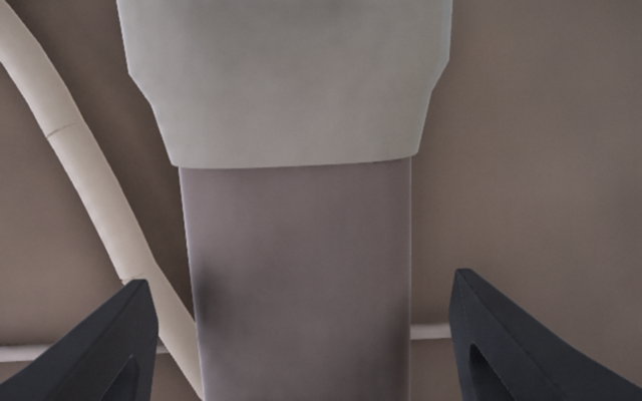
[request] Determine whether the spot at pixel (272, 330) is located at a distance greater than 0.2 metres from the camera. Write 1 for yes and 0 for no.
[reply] 0
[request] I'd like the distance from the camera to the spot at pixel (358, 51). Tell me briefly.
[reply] Around 0.094 metres.
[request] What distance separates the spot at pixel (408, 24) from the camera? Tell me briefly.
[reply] 0.095 metres from the camera.
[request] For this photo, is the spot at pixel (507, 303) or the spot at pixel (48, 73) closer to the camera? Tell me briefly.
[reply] The spot at pixel (507, 303), by the look of it.
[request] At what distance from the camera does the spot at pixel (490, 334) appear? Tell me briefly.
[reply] Looks like 0.091 metres.
